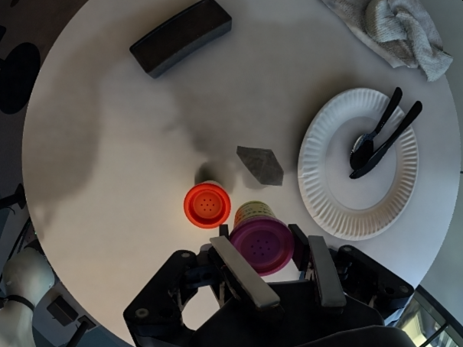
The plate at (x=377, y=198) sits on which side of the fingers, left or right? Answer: Right
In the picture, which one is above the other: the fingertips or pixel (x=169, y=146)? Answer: Pixel (x=169, y=146)
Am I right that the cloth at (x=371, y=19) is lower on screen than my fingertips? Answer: No
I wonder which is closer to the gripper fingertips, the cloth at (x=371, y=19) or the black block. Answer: The black block
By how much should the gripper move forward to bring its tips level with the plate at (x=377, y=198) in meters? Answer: 0.106 metres
